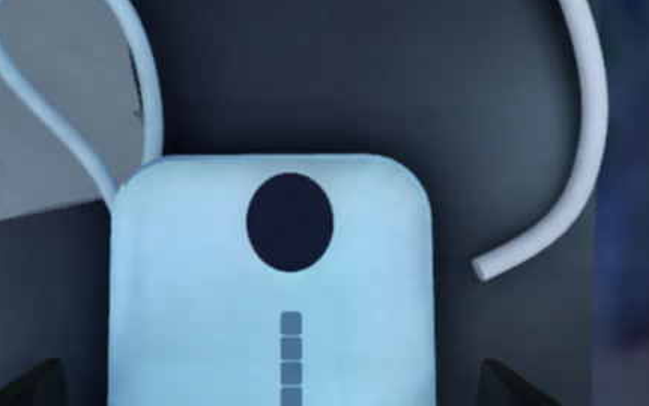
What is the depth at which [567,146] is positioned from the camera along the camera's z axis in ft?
0.591

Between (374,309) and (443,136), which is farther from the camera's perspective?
(443,136)

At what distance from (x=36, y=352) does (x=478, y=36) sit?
0.139 m

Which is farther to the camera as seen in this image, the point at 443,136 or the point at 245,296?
the point at 443,136

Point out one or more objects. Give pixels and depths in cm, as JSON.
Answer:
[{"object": "light blue case", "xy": [295, 293], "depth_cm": 14.9}, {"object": "white cable", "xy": [586, 164], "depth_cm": 17.4}]

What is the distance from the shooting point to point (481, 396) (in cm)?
15.1

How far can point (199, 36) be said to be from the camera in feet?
0.582

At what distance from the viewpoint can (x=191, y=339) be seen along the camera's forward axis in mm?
147

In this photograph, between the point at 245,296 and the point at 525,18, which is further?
the point at 525,18

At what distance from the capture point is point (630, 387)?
18.0cm

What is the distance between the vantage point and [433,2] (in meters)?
0.181

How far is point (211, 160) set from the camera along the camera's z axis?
152 millimetres

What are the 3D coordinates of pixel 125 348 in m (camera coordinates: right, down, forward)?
(-0.043, 0.031, 0.147)

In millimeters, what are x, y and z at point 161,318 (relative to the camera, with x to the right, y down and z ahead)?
(-35, 24, 147)

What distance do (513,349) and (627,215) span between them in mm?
45

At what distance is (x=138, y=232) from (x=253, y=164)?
0.029 metres

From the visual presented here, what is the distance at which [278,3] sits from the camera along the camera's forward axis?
0.179 meters
